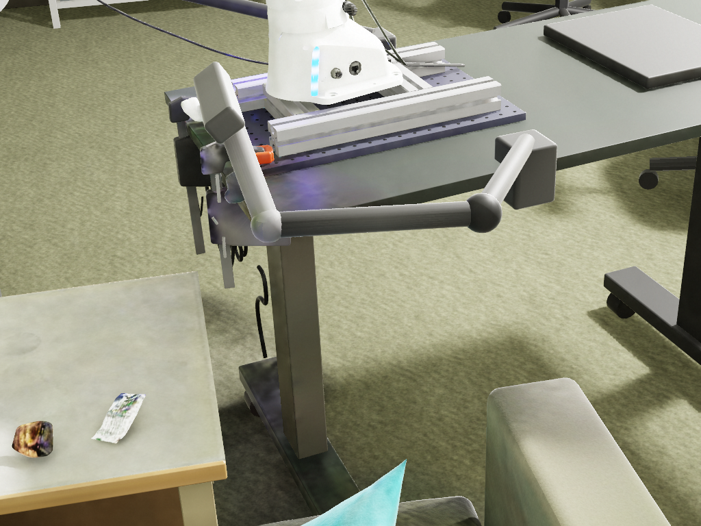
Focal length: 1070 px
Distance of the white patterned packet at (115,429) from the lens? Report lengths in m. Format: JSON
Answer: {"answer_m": 1.54}
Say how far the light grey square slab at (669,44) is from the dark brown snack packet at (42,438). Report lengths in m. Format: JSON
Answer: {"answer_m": 1.27}
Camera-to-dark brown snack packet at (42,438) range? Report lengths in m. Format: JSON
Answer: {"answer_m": 1.50}
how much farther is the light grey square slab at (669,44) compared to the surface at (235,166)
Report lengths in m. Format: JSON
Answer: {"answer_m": 0.72}
